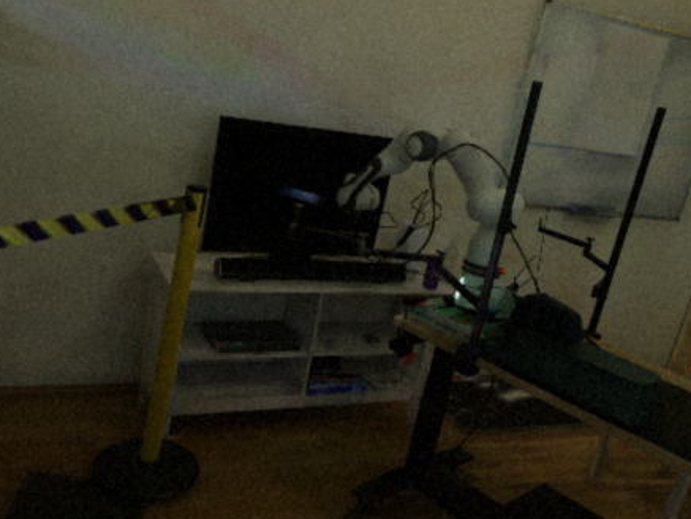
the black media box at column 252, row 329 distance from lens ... 2.9m.
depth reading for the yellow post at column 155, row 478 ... 2.5m.
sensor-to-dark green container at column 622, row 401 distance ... 1.8m.
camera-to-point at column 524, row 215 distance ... 3.6m.
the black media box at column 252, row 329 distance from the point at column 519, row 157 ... 1.4m.
